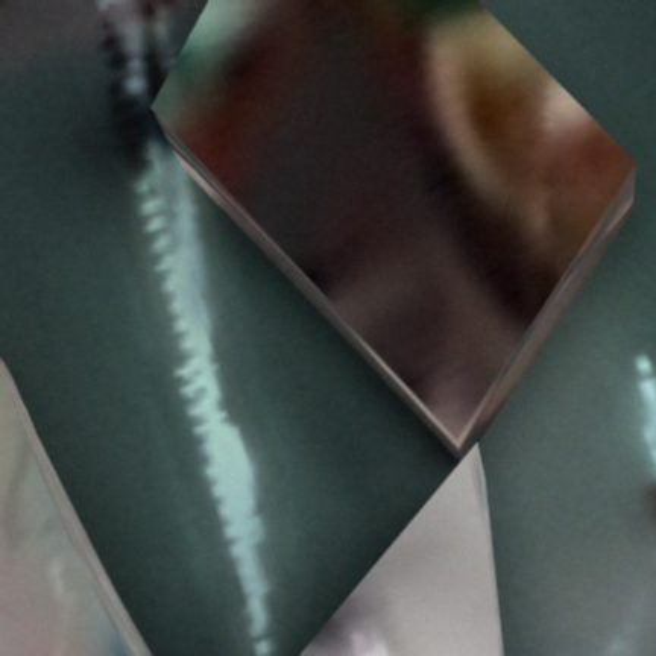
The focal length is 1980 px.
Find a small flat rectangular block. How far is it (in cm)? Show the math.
Position in the image: (428, 278)
Edges: (286, 276), (526, 50)
Span in the image = √((526 - 286)² + (276 - 50)²) = 330 px
Actual span ≈ 6.6 cm
Depth = focal length × actual span / span in the image = 1980 × 6.6 / 330 = 39.6 cm
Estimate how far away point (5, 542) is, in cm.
34.2
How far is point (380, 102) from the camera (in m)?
0.392
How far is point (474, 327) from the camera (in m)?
0.385
